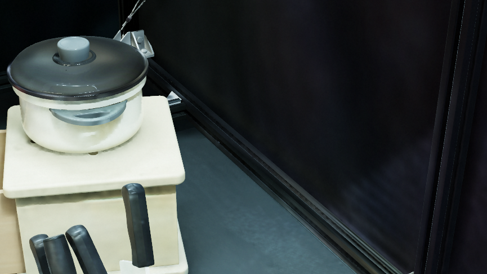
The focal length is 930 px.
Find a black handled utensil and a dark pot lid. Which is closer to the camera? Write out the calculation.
Black handled utensil: pixel (85, 253), depth ≈ 59.9 cm
Dark pot lid: pixel (42, 72), depth ≈ 78.1 cm
Comparison: 59.9 < 78.1
Closer: black handled utensil
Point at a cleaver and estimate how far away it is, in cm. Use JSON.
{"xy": [139, 230], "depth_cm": 61.4}
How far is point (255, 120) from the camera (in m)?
1.003
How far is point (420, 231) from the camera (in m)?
0.757
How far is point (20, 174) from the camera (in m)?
0.777
